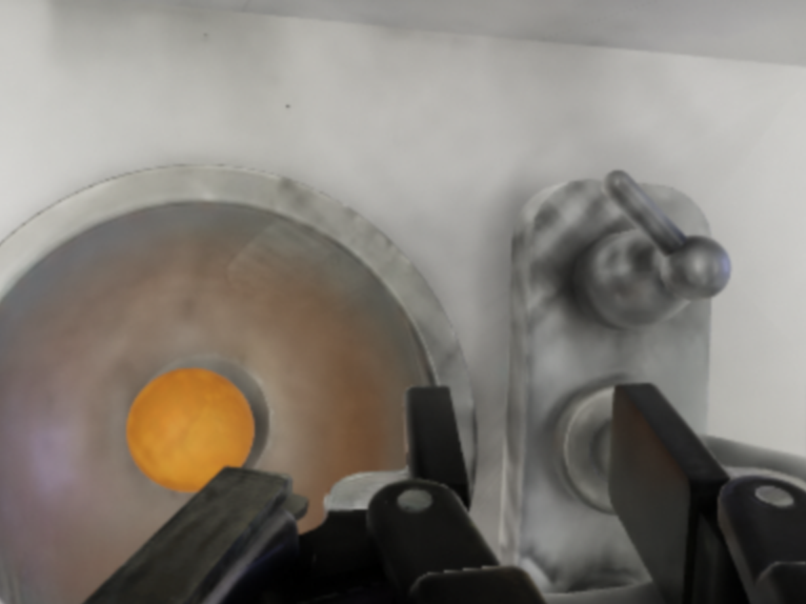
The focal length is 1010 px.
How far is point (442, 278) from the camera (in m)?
0.307
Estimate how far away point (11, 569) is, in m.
0.300
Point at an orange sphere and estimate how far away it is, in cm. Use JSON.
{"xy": [207, 413], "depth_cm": 32.0}
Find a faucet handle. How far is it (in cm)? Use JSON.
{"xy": [613, 295], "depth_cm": 27.6}
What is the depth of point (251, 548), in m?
0.112
